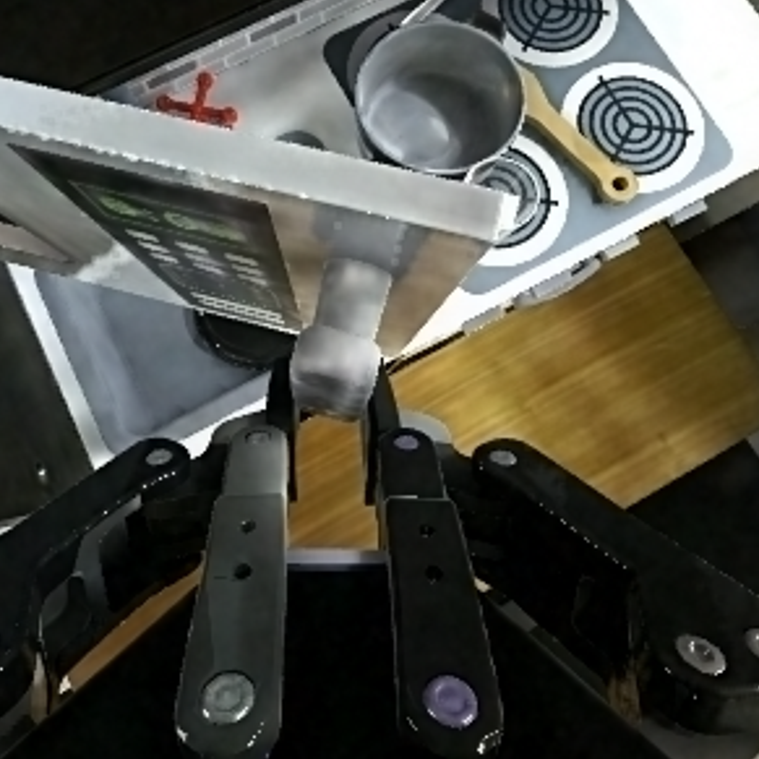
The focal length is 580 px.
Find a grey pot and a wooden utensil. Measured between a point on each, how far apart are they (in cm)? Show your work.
Grey pot: pixel (421, 113), depth ~ 48.3 cm
Wooden utensil: pixel (567, 134), depth ~ 47.0 cm
Gap across the image ~ 11.8 cm
Depth gap = 48.3 - 47.0 = 1.3 cm
Straight-line distance = sqrt(gap across the image**2 + depth gap**2) = sqrt(11.8**2 + 1.3**2) = 11.9 cm
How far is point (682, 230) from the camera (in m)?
1.125
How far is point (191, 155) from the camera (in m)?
0.093
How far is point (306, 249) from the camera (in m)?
0.118
